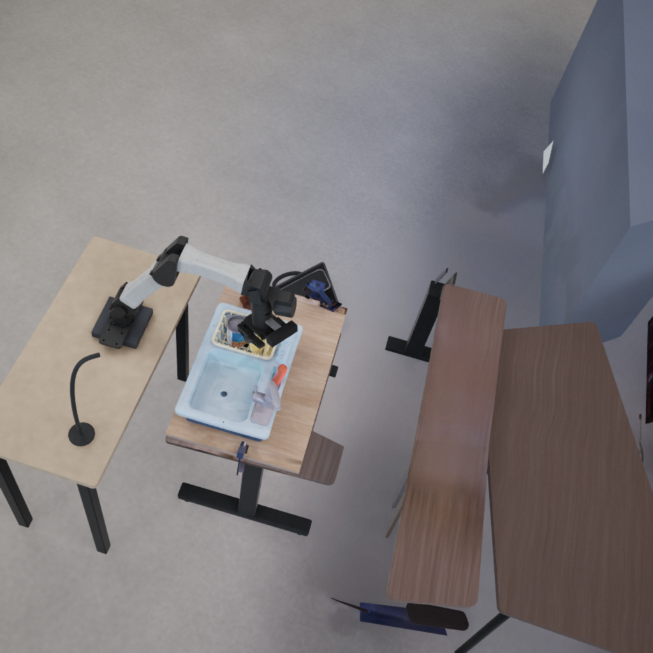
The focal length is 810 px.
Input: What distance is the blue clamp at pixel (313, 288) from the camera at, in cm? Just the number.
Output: 254
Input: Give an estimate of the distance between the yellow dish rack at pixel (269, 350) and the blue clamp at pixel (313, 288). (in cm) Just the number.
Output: 26
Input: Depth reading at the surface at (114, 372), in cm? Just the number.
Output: 240
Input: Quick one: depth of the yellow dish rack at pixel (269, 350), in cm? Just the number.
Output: 242
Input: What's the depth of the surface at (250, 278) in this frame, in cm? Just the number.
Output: 212
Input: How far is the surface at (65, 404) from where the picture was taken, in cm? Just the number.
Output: 232
